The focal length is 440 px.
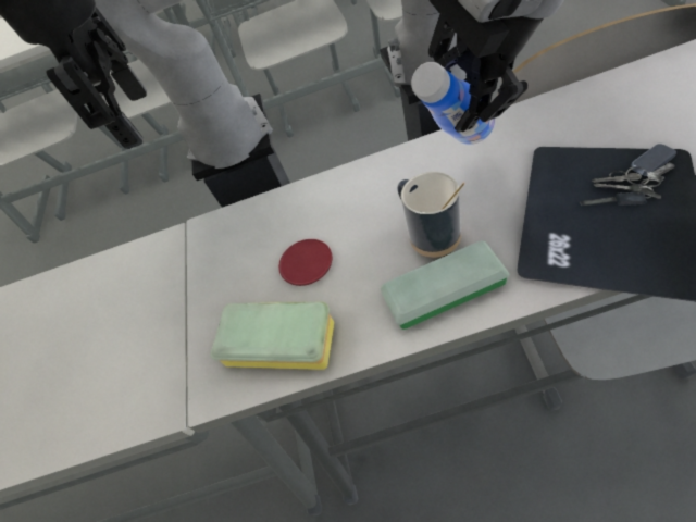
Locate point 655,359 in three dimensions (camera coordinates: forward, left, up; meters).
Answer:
(0.838, -0.589, -0.189)

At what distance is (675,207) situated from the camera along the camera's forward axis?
59.4 cm

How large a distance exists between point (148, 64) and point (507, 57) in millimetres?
576

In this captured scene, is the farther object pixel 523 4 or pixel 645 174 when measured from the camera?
pixel 645 174

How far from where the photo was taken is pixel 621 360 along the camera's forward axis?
2.781ft

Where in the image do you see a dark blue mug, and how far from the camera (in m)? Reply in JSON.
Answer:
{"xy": [424, 220], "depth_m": 0.582}

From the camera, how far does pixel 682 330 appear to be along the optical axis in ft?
2.781

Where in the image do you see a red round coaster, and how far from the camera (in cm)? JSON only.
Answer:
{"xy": [296, 271], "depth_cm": 69.7}

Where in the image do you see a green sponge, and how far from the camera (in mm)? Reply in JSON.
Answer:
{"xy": [443, 290], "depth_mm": 578}

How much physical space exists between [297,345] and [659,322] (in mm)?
740

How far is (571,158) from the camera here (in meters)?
0.696

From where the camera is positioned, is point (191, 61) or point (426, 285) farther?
point (191, 61)

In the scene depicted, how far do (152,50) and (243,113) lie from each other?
0.629 feet

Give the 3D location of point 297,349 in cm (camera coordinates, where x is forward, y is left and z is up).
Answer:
(56.9, 6.6, -11.5)

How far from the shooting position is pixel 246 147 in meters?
0.875

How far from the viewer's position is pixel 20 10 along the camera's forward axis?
0.364 m

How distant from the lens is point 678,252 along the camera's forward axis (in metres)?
0.562

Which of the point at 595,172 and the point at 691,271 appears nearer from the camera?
the point at 691,271

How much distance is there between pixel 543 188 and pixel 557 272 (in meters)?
0.151

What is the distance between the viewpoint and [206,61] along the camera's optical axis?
75.1cm
